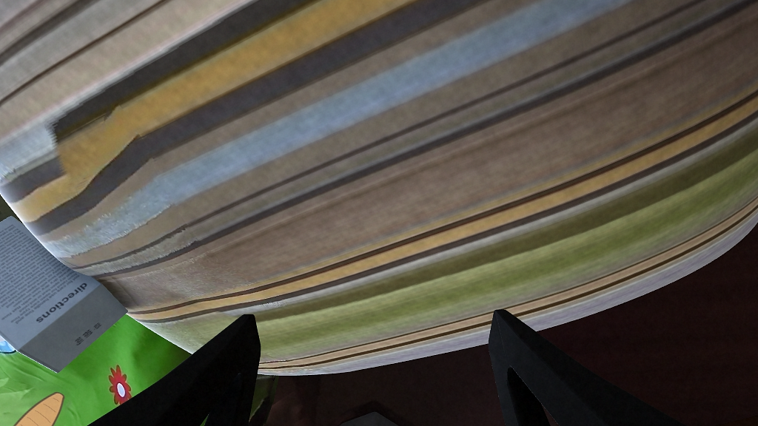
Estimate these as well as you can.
How should I move, left or right, to get my gripper in line with pixel [141, 239]?
(A) left
(B) right
A
For the next grasp on pixel [294, 10], shift left or shift right?
(A) left
(B) right
A
Left/right offset of pixel [714, 19] with respect to the end effector?
(A) 122 mm to the left
(B) 122 mm to the right
B
wrist view, how much up or down to line the jaws with pixel [714, 19]?
(A) 75 mm up
(B) 75 mm down
A
